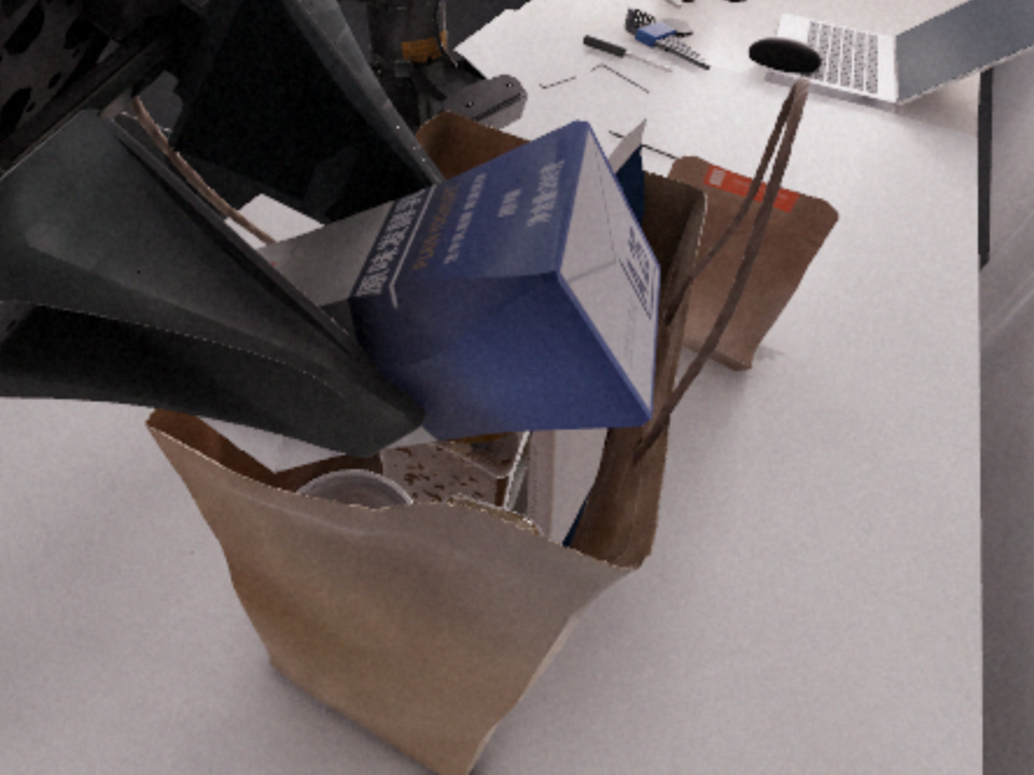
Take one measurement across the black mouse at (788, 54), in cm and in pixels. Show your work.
Actual size ≈ 9.9 cm
Edge pixels: (749, 48), (821, 60)
Size in the image = √((821 − 749)² + (60 − 48)²) = 73 px
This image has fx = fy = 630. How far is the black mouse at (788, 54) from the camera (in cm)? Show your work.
Distance from the camera = focal length × actual size / size in the image = 630 × 9.9 / 73 = 85.4 cm
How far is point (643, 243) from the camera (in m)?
0.130
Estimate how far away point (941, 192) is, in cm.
75.4
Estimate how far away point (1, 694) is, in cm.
36.1
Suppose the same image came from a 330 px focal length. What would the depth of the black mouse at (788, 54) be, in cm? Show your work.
Distance from the camera = focal length × actual size / size in the image = 330 × 9.9 / 73 = 44.8 cm
